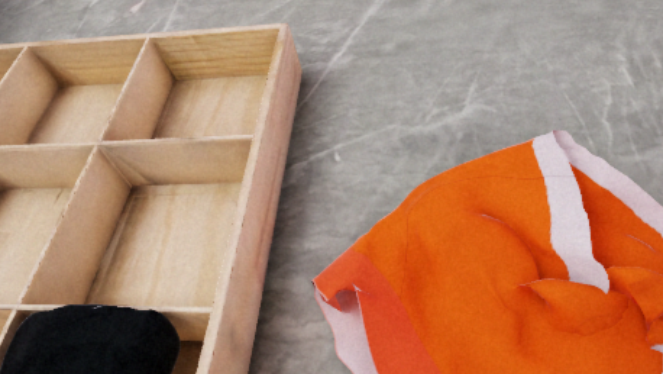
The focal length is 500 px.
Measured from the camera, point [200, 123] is 39 centimeters away.
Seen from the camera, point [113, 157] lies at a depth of 34 centimeters.
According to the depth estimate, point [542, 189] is 27 centimeters from the camera.
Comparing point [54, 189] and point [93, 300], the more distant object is point [54, 189].
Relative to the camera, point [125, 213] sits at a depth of 35 centimeters.
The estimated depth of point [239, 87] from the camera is 41 centimeters.
